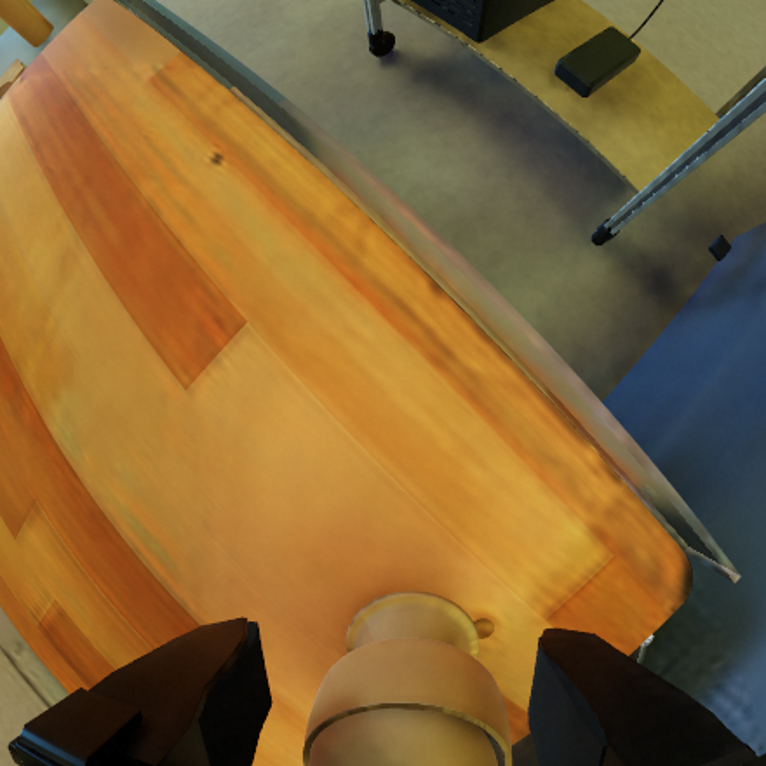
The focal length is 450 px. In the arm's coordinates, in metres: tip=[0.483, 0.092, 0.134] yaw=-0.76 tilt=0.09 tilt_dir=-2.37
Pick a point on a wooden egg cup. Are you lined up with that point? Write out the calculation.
Wooden egg cup: at (397, 648)
Where the gripper would land: (406, 574)
Offset right in the image ≈ -0.001 m
Offset up in the image ≈ -0.002 m
Image right, in the arm's axes = (cos(yaw), sin(yaw)) = (cos(-0.76), sin(-0.76)) = (0.725, -0.689)
Image up, in the arm's axes = (-sin(yaw), cos(yaw)) = (0.689, 0.725)
Move = offset right * image right + offset up * image up = -0.001 * (0.725, -0.689) + (-0.002) * (0.689, 0.725) = (-0.002, -0.001) m
Goal = tip + move = (0.483, 0.092) + (-0.002, -0.001) = (0.481, 0.091) m
Length of the move = sqrt((-0.002)^2 + (-0.001)^2) = 0.002 m
Lined up (within 0.02 m)? 0.002 < 0.02, so yes
